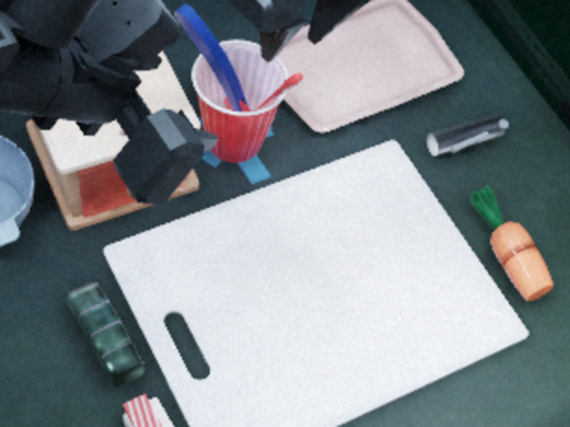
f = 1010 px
Estimate, in the real 3D scene, the distance from the dark green block at (x=110, y=336) to the blue utensil at (x=216, y=52). [centimeters] Return JSON.

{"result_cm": 31.1}

Let me know the depth of the dark green block at (x=110, y=336). [centimeters] Return JSON.

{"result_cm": 97.5}

Depth of the white cutting board at (x=275, y=286) from the viewer? [centimeters] Return JSON.

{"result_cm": 105.4}

Can you estimate how far the white cutting board at (x=275, y=286) is from the orange toy carrot at (x=537, y=281)? [centimeters] Return JSON.

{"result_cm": 27.7}

